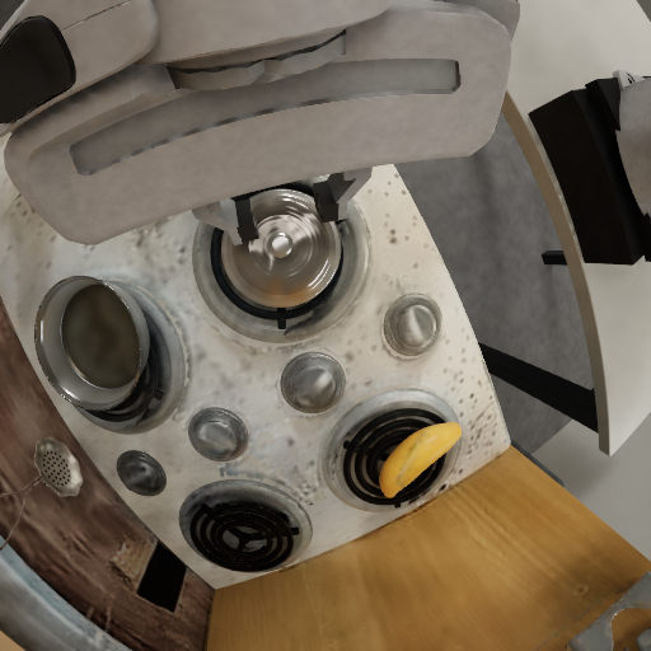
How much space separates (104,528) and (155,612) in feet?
0.298

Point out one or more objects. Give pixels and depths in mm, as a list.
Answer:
- slotted skimmer (57, 472): 182 mm
- yellow banana (418, 448): 235 mm
- silver pot (95, 350): 213 mm

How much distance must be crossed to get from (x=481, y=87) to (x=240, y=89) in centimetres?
9.0

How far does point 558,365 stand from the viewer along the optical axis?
1.134 m

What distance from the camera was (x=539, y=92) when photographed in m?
0.239

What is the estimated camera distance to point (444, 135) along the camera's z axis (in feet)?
0.396

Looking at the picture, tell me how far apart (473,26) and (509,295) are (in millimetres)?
1144

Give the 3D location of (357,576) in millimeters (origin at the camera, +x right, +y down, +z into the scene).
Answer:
(30, 230, 247)

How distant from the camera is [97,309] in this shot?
20.8cm

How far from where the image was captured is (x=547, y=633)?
0.378 ft

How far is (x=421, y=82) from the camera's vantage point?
0.316 ft

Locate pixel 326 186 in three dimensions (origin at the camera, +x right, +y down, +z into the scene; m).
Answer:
(0.000, -0.074, 0.169)

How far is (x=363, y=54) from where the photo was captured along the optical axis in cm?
8.1

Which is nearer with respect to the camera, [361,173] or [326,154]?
[326,154]

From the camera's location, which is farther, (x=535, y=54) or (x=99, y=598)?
(x=535, y=54)

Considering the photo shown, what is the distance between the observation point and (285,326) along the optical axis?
0.774 ft

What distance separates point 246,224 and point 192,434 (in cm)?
17.8
